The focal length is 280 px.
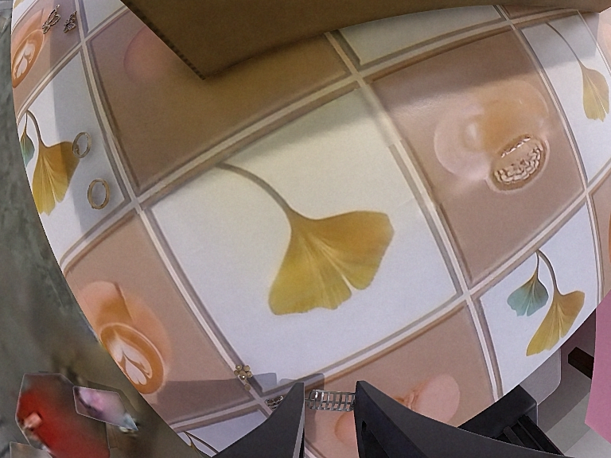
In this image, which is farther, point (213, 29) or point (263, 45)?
point (263, 45)

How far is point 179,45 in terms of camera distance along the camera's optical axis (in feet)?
0.223

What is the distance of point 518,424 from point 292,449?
0.564 metres

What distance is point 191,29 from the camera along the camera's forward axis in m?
0.063

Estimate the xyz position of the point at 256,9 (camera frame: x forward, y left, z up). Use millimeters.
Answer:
(66, 15, 67)

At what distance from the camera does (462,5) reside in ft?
0.292

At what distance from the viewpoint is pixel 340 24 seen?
0.295 ft

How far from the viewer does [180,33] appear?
6.3 centimetres

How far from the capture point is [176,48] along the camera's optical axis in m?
0.069

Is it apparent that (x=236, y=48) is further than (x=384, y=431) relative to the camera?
Yes

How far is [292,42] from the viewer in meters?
0.094

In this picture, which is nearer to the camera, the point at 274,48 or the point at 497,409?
the point at 274,48

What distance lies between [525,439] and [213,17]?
617 millimetres

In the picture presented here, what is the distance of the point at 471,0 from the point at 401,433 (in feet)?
0.541

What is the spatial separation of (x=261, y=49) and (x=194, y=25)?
35mm

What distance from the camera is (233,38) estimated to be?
0.253 feet

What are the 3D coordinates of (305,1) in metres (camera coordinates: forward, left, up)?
(0.069, 0.000, 0.073)

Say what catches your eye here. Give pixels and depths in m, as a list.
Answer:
- gold hoop earring (105,184): 0.099 m
- silver hair clip (348,393): 0.081 m
